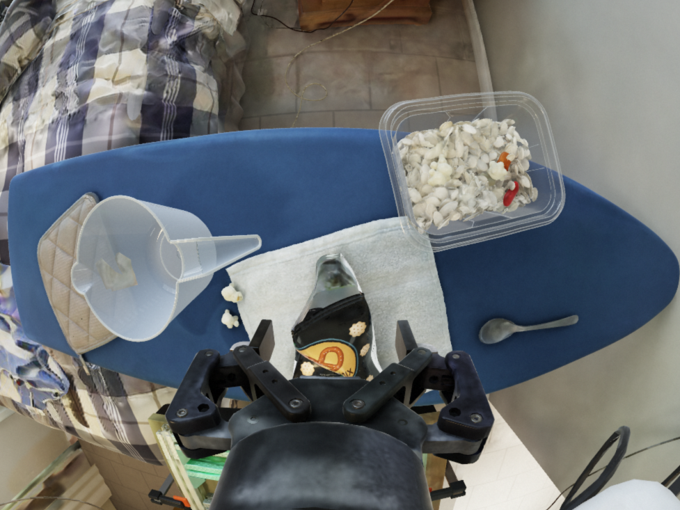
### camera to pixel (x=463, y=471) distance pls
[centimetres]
136.0cm.

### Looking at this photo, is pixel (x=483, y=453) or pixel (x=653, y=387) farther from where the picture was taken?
Pixel (x=483, y=453).

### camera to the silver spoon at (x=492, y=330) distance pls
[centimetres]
34.2cm.

